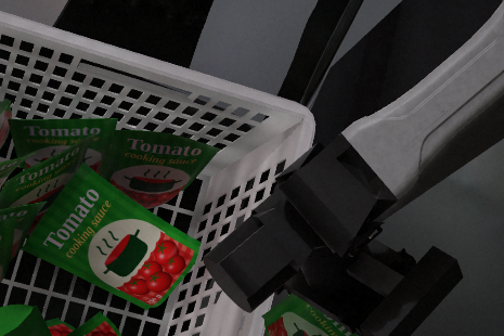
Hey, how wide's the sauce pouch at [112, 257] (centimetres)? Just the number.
10
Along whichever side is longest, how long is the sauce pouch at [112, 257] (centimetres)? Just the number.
16
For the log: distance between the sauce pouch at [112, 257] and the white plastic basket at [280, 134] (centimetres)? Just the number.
23
